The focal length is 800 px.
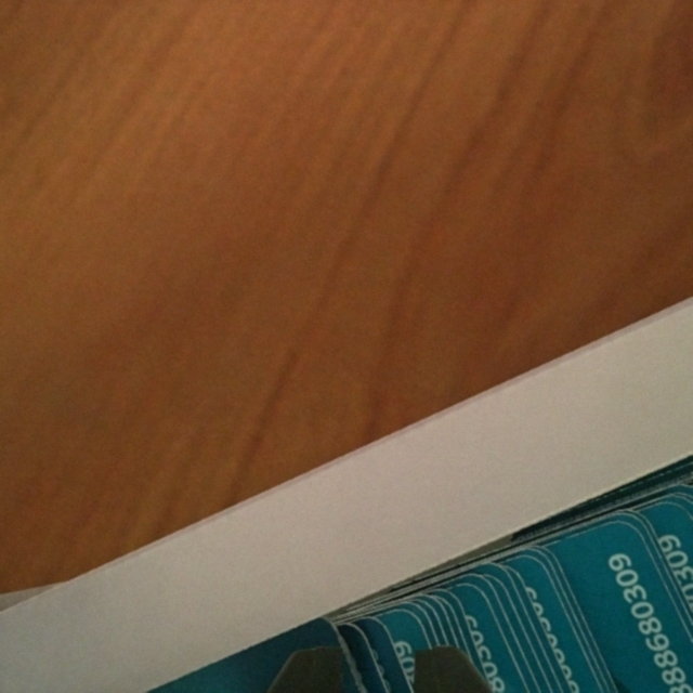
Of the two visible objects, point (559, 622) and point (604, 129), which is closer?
point (559, 622)

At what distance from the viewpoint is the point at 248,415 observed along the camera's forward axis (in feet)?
0.473

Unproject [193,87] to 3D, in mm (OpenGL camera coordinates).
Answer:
(-30, 50, -155)

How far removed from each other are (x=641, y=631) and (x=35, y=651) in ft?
0.262

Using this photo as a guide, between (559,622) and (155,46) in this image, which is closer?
(559,622)

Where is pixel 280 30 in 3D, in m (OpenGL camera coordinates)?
(-0.013, 0.060, -0.153)

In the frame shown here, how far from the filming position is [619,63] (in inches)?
5.58

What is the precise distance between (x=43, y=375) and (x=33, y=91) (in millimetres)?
57

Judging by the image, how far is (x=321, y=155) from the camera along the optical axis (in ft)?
0.487

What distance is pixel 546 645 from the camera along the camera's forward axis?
0.111m

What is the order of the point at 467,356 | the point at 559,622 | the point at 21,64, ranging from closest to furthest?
the point at 559,622 < the point at 467,356 < the point at 21,64

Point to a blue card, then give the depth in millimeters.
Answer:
(369, 670), 113 millimeters

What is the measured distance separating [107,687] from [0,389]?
0.345ft

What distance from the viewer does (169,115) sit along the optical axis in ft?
0.508

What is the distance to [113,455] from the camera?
0.147 m

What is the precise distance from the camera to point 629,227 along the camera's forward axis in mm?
138

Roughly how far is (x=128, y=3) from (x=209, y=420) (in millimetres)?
85

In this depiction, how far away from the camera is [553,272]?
139 mm
